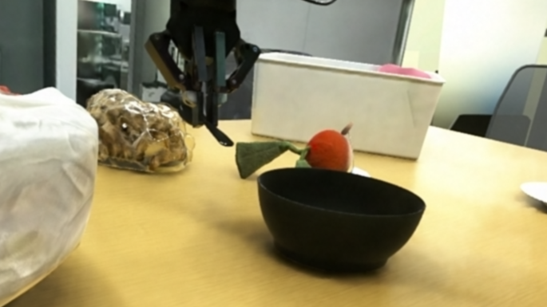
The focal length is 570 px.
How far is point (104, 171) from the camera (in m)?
0.788
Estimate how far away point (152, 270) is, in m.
0.502
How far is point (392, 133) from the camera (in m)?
1.118
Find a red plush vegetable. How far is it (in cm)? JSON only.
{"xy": [332, 151], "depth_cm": 81.6}
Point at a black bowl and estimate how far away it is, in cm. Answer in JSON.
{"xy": [330, 218], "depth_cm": 50.3}
